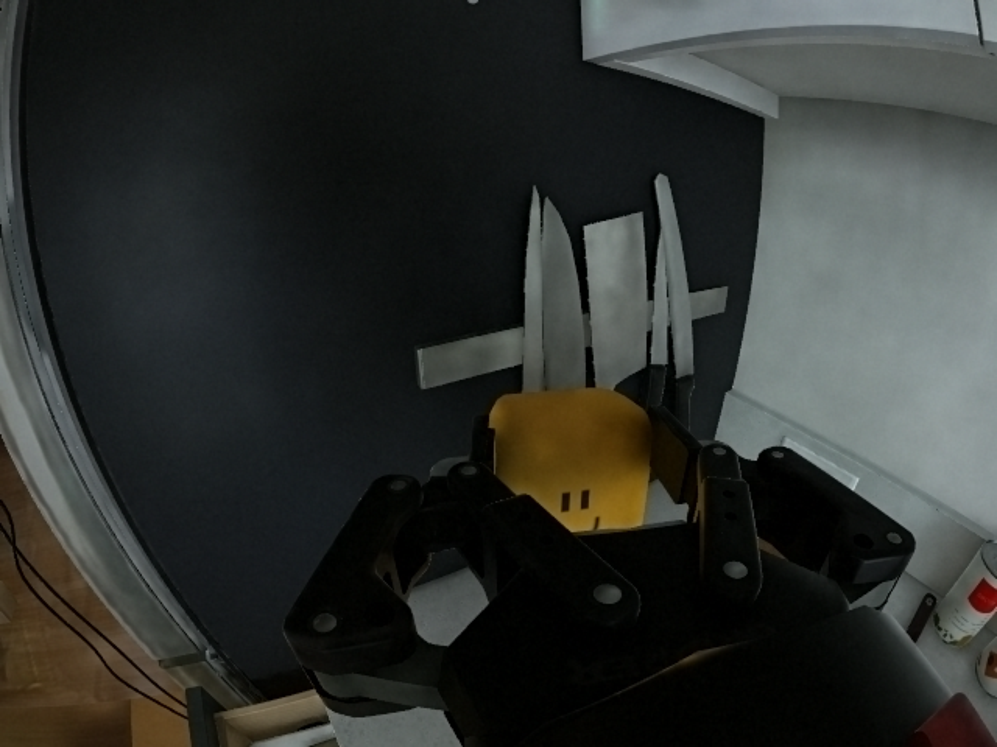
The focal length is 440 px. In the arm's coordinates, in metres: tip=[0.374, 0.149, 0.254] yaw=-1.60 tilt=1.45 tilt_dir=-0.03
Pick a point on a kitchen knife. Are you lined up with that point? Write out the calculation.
Kitchen knife: at (533, 238)
Where the gripper would land if lowered vertically: (537, 716)
Offset right in the picture ≈ 0.012 m
Offset up in the picture ≈ 0.202 m
Picture right, in the arm's axes = (cos(yaw), sin(yaw)) = (cos(-1.60), sin(-1.60)) = (-0.029, -1.000)
Picture up, in the arm's axes = (-sin(yaw), cos(yaw)) = (1.000, -0.029)
Move = offset right · picture right + offset up · picture up = 0.012 · (-0.029, -1.000) + 0.202 · (1.000, -0.029) = (0.202, -0.018) m
Target = tip + move = (0.374, 0.149) + (0.202, -0.018) = (0.576, 0.131) m
Length of the move = √(0.202² + (-0.018)²) = 0.203 m
Lined up (within 0.02 m)? 0.203 ≥ 0.02, so no
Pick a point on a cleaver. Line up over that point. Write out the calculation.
Cleaver: at (608, 287)
Where the gripper would land if lowered vertically: (537, 716)
Offset right in the picture ≈ 0.087 m
Offset up in the picture ≈ 0.241 m
Picture right, in the arm's axes = (cos(yaw), sin(yaw)) = (cos(-1.60), sin(-1.60)) = (-0.029, -1.000)
Picture up, in the arm's axes = (-sin(yaw), cos(yaw)) = (1.000, -0.029)
Move = offset right · picture right + offset up · picture up = 0.087 · (-0.029, -1.000) + 0.241 · (1.000, -0.029) = (0.238, -0.094) m
Target = tip + move = (0.374, 0.149) + (0.238, -0.094) = (0.612, 0.055) m
Length of the move = √(0.238² + (-0.094)²) = 0.256 m
Lined up before the move (within 0.02 m)? 0.256 ≥ 0.02, so no
